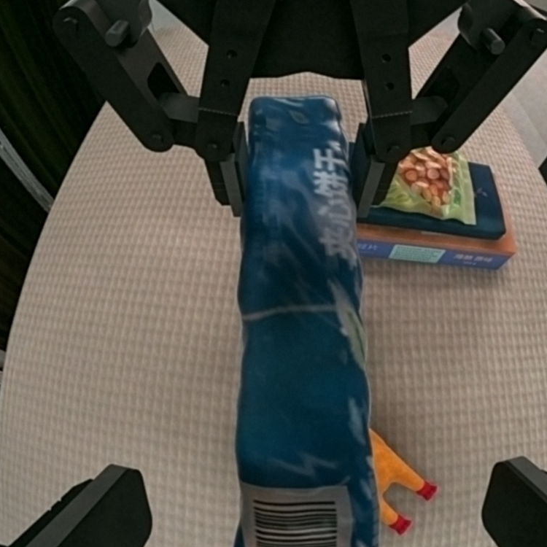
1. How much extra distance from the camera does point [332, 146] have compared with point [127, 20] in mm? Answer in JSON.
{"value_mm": 67}
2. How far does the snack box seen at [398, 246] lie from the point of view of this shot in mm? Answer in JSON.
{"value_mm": 264}
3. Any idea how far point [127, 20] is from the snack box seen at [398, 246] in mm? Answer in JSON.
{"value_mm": 248}
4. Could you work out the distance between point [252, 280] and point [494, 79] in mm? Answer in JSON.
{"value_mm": 99}
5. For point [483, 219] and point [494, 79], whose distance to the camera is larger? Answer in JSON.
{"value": "point [483, 219]"}
